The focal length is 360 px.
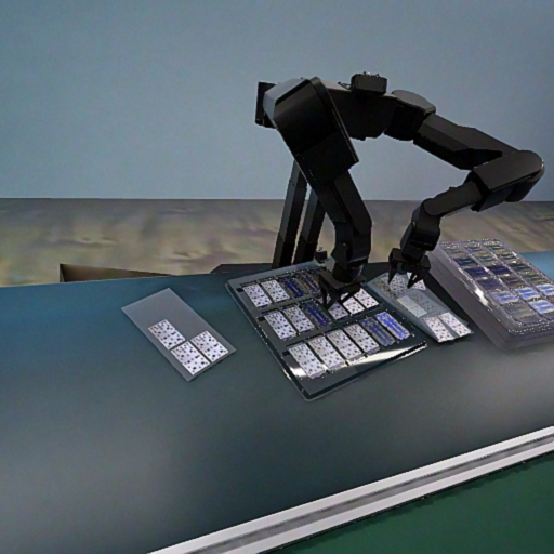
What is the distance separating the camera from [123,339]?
29.69 inches

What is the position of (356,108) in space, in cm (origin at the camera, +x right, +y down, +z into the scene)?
(22.0, -46.5, 98.7)

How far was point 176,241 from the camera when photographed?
2306 mm

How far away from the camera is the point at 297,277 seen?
1003 mm

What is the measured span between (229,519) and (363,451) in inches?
10.12

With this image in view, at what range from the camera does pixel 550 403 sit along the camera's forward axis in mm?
808

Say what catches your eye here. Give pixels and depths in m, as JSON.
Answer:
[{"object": "backing sheet", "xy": [171, 306], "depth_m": 0.846}]

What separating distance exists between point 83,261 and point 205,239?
2.391ft

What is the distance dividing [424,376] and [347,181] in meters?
0.47

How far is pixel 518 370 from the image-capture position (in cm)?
87.3

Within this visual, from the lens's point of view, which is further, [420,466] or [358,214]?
[358,214]

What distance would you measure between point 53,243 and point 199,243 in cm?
83.7

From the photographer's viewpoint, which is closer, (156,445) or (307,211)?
(156,445)

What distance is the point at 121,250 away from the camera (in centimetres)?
214.2

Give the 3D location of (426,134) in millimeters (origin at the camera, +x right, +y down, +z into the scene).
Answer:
(429, -407, 1022)

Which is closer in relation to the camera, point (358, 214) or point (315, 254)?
point (358, 214)

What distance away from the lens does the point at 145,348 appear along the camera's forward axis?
0.74 metres

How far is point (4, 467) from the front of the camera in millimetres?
533
